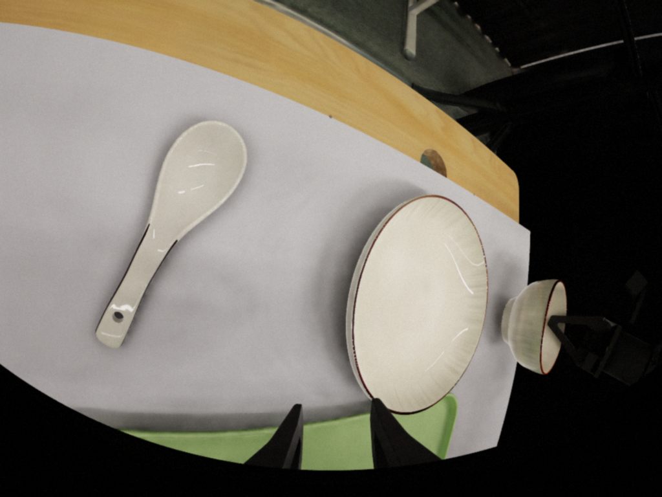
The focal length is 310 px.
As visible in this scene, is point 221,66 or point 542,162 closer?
point 221,66

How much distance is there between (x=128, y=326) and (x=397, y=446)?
0.136m

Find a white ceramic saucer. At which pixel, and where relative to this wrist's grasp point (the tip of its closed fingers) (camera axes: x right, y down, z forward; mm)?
(427, 265), offset (82, -57, 140)

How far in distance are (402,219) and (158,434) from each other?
21.9cm

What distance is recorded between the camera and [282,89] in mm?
220

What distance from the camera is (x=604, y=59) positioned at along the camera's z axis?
2.196 feet

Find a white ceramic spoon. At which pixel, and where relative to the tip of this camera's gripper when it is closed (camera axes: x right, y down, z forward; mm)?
[197,189], offset (-78, -105, 37)

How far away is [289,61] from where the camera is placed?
0.731ft

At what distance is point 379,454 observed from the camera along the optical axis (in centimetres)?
10.6

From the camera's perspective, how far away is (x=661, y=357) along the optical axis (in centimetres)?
63.0

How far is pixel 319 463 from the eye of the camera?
0.679ft

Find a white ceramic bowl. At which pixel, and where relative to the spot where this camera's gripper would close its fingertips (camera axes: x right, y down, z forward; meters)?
(533, 353), offset (0.219, 0.043, 0.155)

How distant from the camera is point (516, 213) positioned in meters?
0.455

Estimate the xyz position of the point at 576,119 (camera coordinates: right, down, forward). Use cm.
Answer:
(113.6, -59.7, 105.7)

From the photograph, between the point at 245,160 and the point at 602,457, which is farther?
the point at 245,160

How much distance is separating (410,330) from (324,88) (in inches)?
8.58

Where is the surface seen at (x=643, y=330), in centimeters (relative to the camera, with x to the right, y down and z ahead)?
(114.6, 30.0, 71.4)

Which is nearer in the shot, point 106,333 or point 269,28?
point 106,333

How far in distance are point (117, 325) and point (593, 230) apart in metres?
1.429

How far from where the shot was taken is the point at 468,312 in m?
0.293
